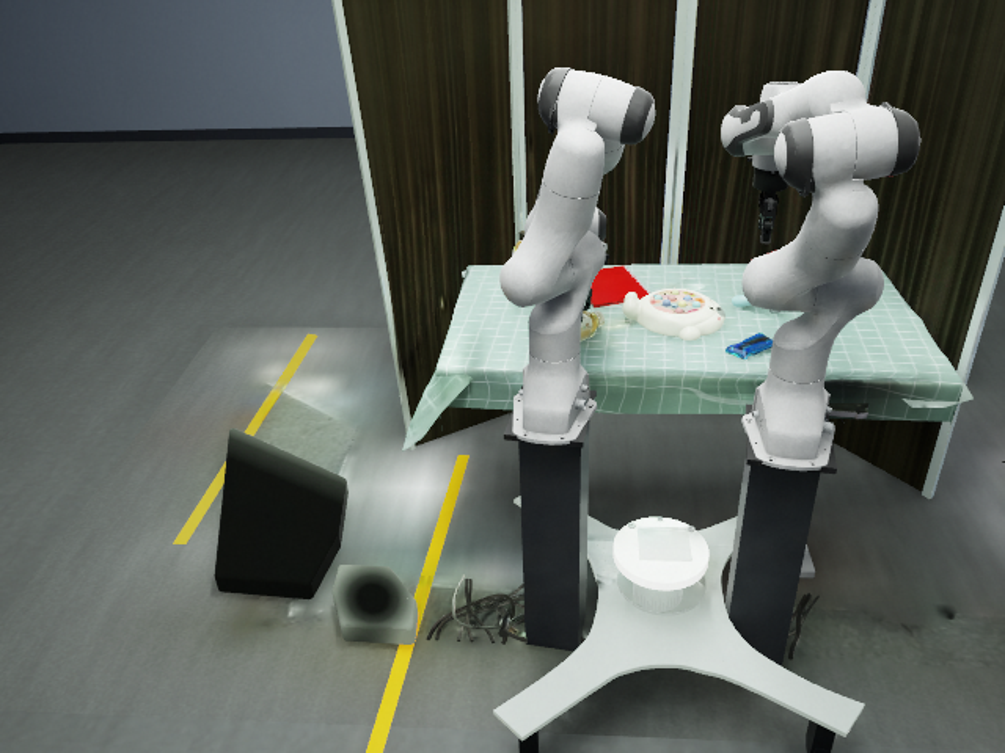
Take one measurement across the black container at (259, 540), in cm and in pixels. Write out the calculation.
True span ≈ 39.4 cm
Opposite edges: (221, 509), (343, 522)
Span in pixels = √((343 - 221)² + (522 - 509)²) = 123 px
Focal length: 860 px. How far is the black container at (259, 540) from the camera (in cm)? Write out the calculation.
Depth = focal length × true span / span in pixels = 860 × 39.4 / 123 = 275.5 cm
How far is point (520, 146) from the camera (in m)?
2.679
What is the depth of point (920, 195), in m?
2.389
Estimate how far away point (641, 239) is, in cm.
287.7
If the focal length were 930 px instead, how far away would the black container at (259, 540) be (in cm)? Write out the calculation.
Depth = focal length × true span / span in pixels = 930 × 39.4 / 123 = 297.9 cm
